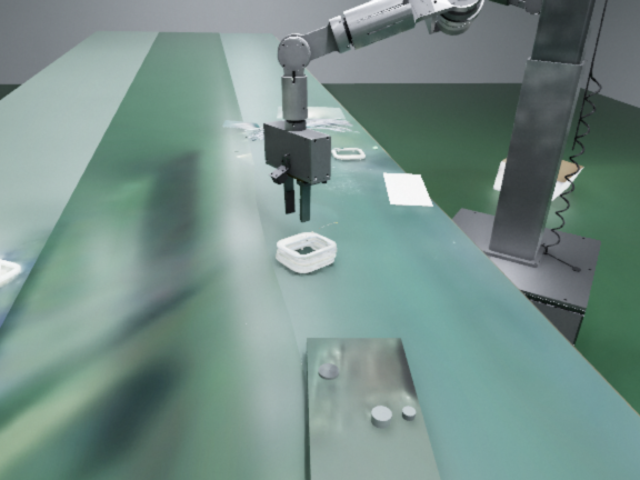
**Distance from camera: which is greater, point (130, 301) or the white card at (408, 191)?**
the white card at (408, 191)

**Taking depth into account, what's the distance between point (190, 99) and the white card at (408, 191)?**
1.17 m

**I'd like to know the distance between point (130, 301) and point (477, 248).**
0.67 m

